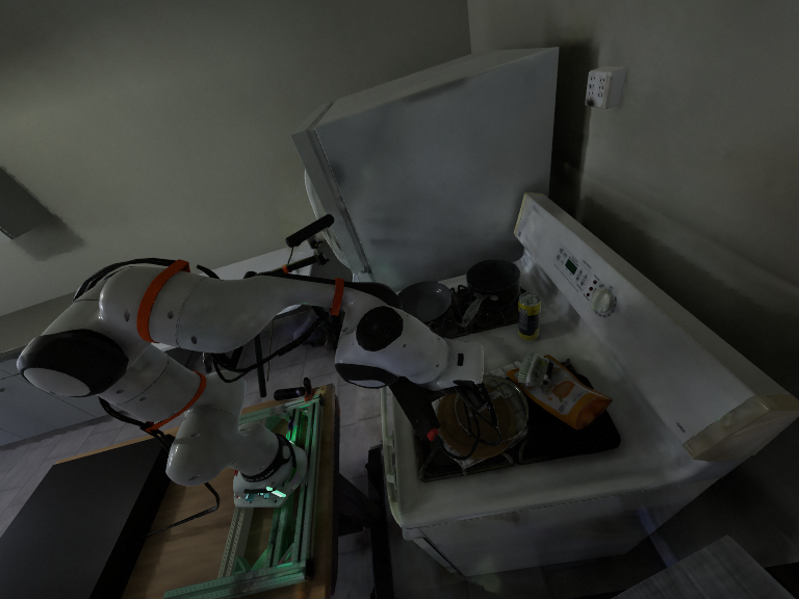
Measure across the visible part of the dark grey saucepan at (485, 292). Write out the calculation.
Physical size ~ 15.1 cm
Opposite edges: (468, 291), (517, 296)
Size in pixels = sqrt((517 - 468)**2 + (296 - 291)**2) = 49 px
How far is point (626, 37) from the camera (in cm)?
67.7
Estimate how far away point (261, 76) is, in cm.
161.1
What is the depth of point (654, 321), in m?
0.519
